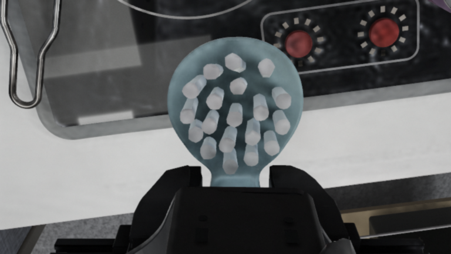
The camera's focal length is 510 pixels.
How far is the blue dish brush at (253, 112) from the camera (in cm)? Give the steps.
Physical size ≈ 4.1 cm
Endpoints: (167, 112), (302, 112)
Apparent size = 302 − 167 = 135 px
Depth = focal length × physical size / apparent size = 510 × 4.1 / 135 = 15.5 cm
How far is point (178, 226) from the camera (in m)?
0.094
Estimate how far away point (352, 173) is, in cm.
25.6
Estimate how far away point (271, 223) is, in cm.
9.6
